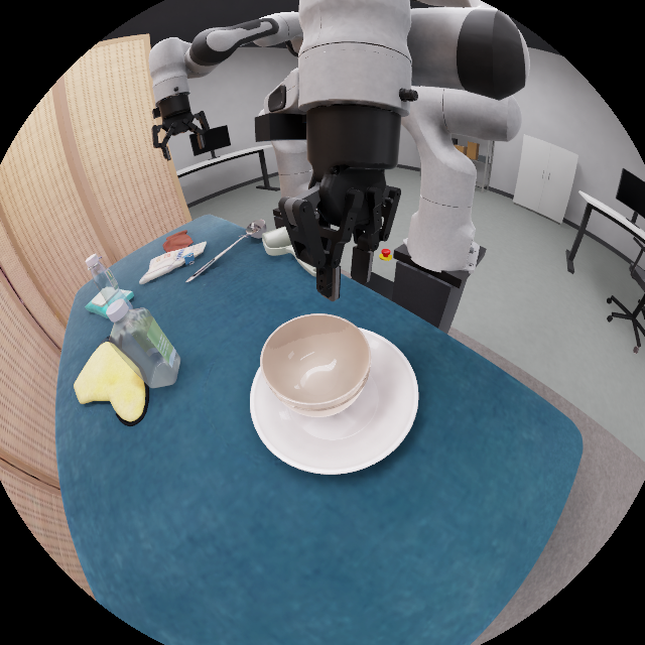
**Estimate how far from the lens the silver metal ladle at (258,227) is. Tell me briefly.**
I'd say 68.8 cm.

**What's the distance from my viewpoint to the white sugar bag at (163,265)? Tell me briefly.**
That's 59.5 cm.

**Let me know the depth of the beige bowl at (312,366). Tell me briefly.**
31.4 cm from the camera.

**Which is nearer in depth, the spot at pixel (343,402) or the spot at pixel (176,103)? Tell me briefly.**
That would be the spot at pixel (343,402).

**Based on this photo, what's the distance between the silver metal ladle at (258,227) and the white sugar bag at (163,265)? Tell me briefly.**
approx 30.4 cm

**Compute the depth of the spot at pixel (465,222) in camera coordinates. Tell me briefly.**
It's roughly 40.1 cm from the lens.

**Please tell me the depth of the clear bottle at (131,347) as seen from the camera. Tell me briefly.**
It's about 26.5 cm away.

